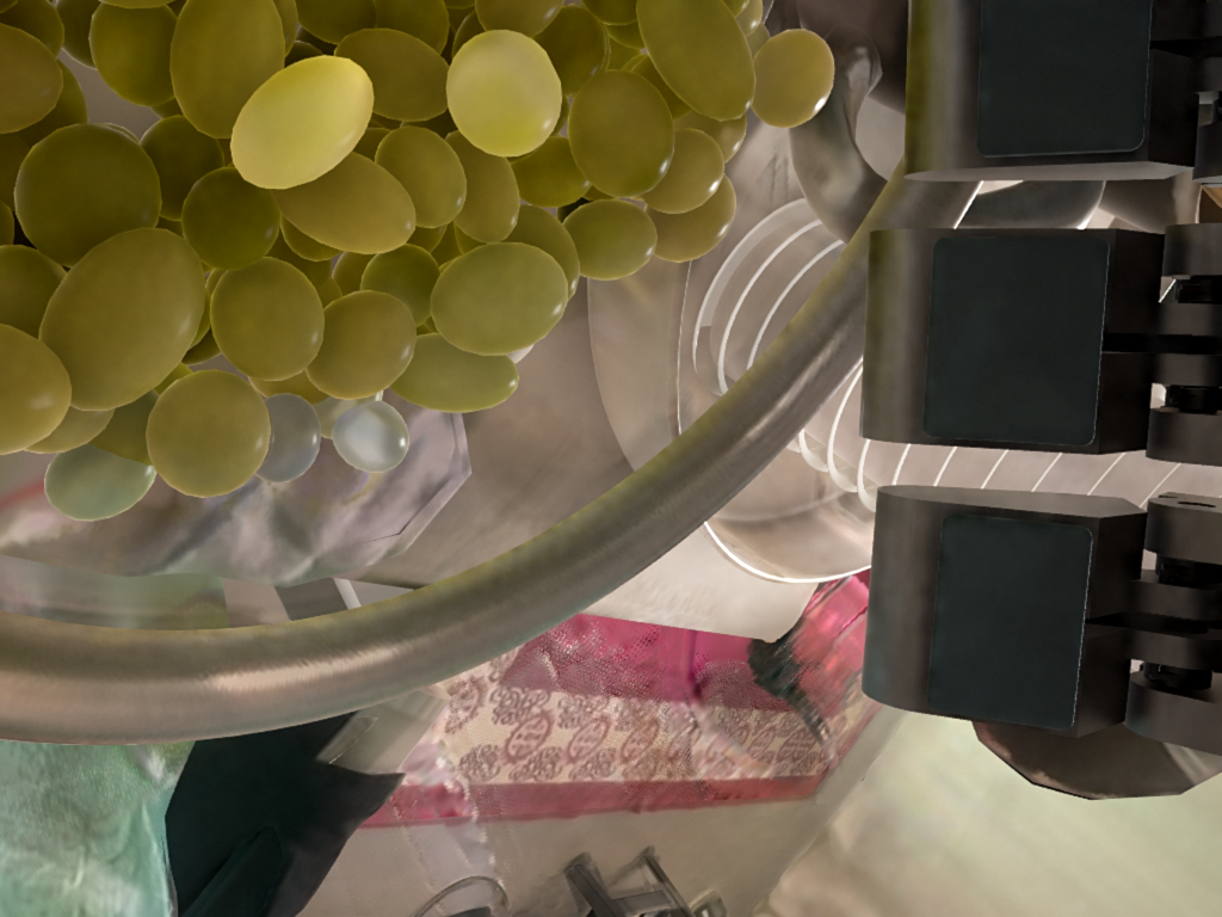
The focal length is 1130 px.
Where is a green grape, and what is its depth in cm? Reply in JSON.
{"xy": [512, 106], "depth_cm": 17.9}
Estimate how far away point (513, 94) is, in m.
0.179
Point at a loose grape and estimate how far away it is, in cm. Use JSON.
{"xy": [143, 288], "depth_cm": 15.6}
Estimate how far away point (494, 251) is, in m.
0.201
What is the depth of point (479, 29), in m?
0.211
